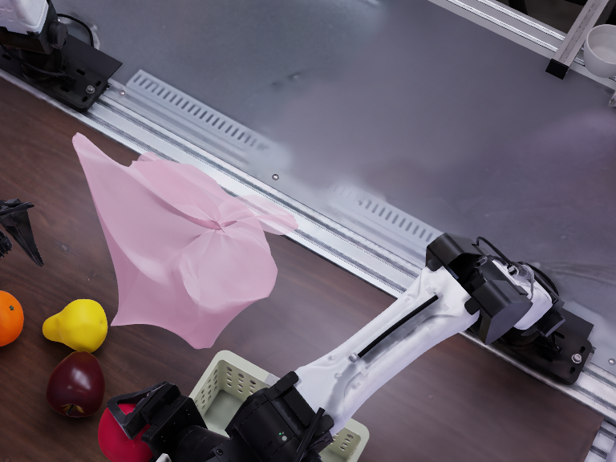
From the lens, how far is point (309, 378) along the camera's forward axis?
88.2 centimetres

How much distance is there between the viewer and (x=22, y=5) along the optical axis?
1265 mm

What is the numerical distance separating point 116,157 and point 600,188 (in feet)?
2.361

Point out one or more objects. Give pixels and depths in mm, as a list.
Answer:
- dark red apple [70,389]: 1160 mm
- yellow pear [88,327]: 1212 mm
- pink crumpled sheet [174,216]: 1215 mm
- orange [3,318]: 1203 mm

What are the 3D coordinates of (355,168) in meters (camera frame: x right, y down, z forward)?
(0.071, -0.093, 1.445)

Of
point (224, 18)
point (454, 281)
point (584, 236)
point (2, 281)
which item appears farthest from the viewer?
point (224, 18)

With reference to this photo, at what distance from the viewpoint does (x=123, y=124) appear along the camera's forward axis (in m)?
1.449

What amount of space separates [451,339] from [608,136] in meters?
0.445

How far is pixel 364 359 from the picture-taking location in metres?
0.884

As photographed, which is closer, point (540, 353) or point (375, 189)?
point (540, 353)

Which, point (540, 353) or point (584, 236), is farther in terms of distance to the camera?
point (584, 236)

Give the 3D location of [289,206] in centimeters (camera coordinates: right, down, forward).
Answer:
(-2.6, -3.6, 141.3)

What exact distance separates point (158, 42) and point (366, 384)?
2.751ft

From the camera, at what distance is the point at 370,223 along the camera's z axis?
139.7cm

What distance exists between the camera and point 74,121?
144.1 centimetres

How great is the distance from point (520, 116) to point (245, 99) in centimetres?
42.8

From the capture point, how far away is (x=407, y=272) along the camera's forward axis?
1.377 m

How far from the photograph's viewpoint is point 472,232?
1.406 metres
